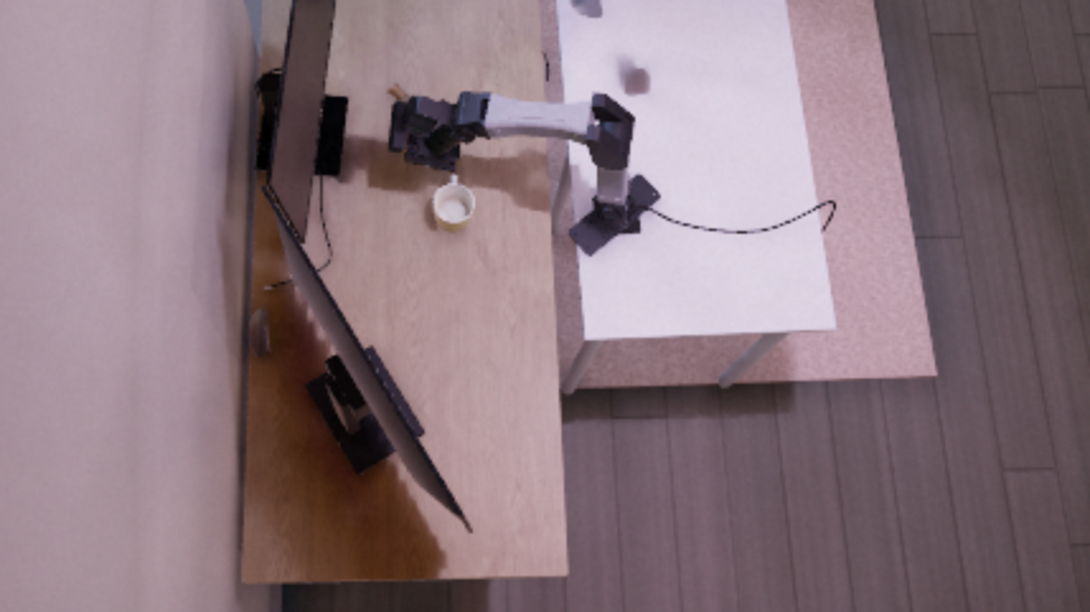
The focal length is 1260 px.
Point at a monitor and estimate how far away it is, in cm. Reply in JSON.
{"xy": [379, 415], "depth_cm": 200.4}
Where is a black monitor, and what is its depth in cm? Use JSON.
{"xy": [308, 128], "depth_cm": 238.1}
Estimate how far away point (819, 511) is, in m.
3.091
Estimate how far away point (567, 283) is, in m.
3.258
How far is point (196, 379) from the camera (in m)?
1.951
